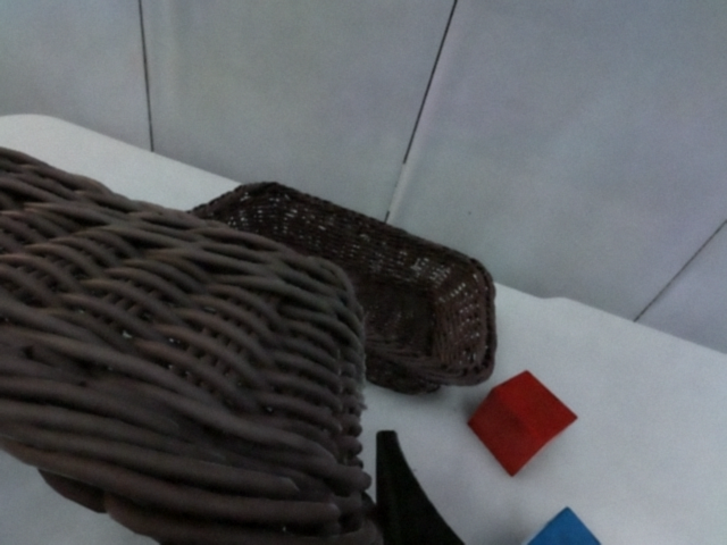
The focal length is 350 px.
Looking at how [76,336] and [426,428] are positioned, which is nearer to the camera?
[76,336]

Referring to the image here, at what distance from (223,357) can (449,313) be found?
1.036ft

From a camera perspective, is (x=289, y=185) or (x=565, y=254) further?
(x=289, y=185)

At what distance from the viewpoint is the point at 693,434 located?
35.9 centimetres

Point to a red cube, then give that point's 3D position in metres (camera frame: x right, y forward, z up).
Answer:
[509, 433], at (0.110, 0.264, -0.121)

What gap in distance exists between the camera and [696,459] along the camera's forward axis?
332 mm

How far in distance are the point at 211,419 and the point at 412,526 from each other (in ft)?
0.174

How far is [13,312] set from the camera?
0.068 m

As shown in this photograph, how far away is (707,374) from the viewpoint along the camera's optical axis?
1.501 feet

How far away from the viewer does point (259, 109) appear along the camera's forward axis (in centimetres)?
50.4

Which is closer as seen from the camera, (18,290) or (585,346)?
(18,290)

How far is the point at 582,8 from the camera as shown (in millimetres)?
373

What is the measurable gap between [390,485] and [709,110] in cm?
53.0

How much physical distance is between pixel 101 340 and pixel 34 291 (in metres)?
0.023

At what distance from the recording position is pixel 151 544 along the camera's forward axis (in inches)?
7.32

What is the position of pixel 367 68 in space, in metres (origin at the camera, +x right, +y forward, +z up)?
(0.005, 0.448, 0.259)

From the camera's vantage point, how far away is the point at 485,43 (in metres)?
0.408

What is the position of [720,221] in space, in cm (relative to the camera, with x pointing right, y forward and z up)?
(44.3, 43.7, 6.3)
